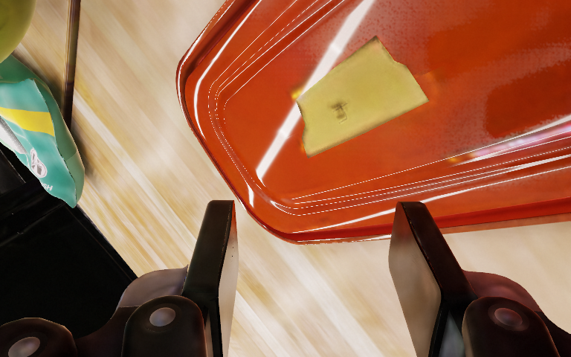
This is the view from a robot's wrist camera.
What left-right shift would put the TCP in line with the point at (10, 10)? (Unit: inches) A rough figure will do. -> 6 inches to the left
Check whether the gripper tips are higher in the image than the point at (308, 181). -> Nope
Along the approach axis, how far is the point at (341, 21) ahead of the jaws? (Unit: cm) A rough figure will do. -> 4 centimetres
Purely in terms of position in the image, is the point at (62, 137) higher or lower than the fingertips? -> Higher
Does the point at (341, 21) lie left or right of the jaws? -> Right
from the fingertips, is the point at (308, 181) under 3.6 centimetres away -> Nope
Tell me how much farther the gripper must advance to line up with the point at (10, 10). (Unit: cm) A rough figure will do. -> 15 centimetres
